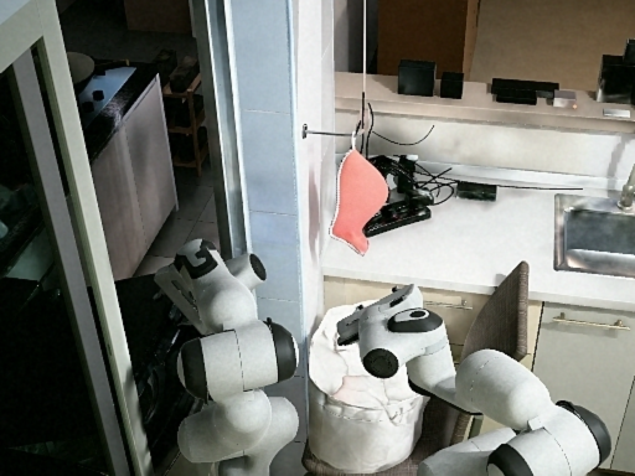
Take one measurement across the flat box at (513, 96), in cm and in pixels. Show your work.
Real size ≈ 12.5 cm
Edge pixels: (497, 95), (536, 98)
Size in the image = √((536 − 497)² + (98 − 95)²) = 39 px
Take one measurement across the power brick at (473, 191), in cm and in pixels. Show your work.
Real size ≈ 13.1 cm
Edge pixels: (456, 190), (497, 193)
Size in the image = √((497 − 456)² + (193 − 190)²) = 41 px
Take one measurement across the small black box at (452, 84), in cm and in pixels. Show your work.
Real size ≈ 8.8 cm
Edge pixels: (452, 71), (452, 98)
Size in the image = 98 − 71 = 27 px
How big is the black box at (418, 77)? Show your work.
Real size ≈ 12.1 cm
Edge pixels: (398, 76), (435, 79)
Size in the image = √((435 − 398)² + (79 − 76)²) = 37 px
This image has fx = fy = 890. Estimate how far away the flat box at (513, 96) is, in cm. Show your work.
Depth = focal length × real size ÷ size in the image = 890 × 12.5 ÷ 39 = 285.3 cm
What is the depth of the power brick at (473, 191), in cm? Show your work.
Depth = focal length × real size ÷ size in the image = 890 × 13.1 ÷ 41 = 284.4 cm
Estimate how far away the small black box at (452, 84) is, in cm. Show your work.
Depth = focal length × real size ÷ size in the image = 890 × 8.8 ÷ 27 = 290.1 cm
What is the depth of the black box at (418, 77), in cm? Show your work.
Depth = focal length × real size ÷ size in the image = 890 × 12.1 ÷ 37 = 291.1 cm
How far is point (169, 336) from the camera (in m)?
2.09
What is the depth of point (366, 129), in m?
2.74
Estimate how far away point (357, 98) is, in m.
2.95
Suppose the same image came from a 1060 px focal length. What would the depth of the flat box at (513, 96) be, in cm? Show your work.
Depth = focal length × real size ÷ size in the image = 1060 × 12.5 ÷ 39 = 339.7 cm
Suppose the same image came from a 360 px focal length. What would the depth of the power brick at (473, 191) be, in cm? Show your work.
Depth = focal length × real size ÷ size in the image = 360 × 13.1 ÷ 41 = 115.0 cm
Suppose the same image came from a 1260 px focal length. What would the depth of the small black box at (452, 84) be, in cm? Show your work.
Depth = focal length × real size ÷ size in the image = 1260 × 8.8 ÷ 27 = 410.7 cm
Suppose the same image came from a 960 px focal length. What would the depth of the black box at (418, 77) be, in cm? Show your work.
Depth = focal length × real size ÷ size in the image = 960 × 12.1 ÷ 37 = 313.9 cm
